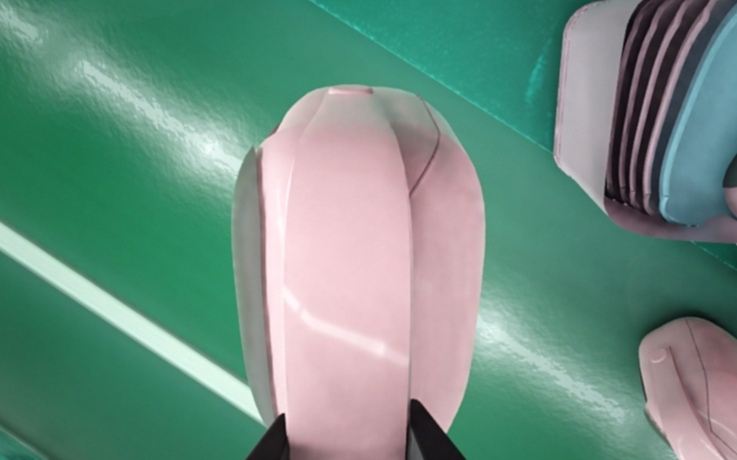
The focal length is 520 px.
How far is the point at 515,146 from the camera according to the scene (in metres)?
0.36

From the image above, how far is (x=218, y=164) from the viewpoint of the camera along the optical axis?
1.476 feet

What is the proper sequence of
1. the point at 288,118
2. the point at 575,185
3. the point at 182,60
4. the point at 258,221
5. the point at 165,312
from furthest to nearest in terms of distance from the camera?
the point at 165,312 > the point at 182,60 > the point at 575,185 > the point at 288,118 > the point at 258,221

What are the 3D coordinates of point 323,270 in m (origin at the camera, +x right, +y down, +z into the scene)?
(-0.007, 0.007, 0.084)

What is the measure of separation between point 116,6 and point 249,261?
15.16 inches

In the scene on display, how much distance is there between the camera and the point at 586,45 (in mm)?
257

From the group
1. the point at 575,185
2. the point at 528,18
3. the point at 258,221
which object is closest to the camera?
the point at 258,221

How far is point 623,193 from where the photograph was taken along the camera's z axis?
25.8 cm

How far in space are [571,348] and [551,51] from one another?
0.24 m

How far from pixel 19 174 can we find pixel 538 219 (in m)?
0.51

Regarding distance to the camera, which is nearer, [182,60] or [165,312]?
[182,60]

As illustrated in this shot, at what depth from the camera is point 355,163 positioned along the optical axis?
0.09 metres

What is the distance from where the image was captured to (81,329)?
0.62m

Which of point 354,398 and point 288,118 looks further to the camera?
point 288,118

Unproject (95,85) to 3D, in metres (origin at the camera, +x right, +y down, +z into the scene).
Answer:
(-0.240, -0.127, 0.454)

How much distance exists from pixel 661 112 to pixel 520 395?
1.007ft

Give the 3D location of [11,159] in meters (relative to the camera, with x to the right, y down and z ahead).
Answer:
(-0.365, -0.073, 0.528)

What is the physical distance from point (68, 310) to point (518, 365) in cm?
51.4

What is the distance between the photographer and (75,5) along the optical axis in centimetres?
42.4

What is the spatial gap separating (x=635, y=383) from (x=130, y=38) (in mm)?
497

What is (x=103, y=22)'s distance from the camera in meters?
0.42

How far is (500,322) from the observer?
43.1 cm

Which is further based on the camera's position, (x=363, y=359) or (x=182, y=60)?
(x=182, y=60)
